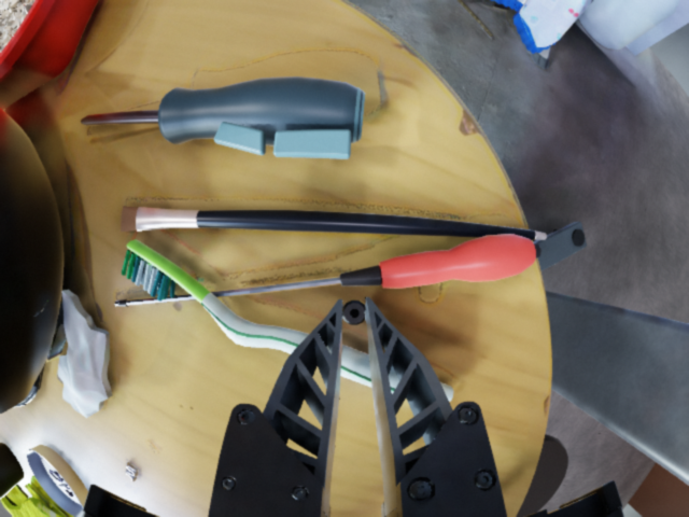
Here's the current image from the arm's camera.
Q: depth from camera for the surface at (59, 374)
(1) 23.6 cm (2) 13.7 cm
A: 2
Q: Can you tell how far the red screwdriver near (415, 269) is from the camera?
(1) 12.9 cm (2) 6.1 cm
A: 1
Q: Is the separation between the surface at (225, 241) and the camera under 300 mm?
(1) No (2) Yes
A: 2
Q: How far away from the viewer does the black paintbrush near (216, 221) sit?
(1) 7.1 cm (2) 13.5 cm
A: 2
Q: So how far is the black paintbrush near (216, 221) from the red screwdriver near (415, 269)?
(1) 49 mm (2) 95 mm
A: 2
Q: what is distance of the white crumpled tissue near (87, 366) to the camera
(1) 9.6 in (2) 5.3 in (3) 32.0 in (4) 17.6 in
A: 2
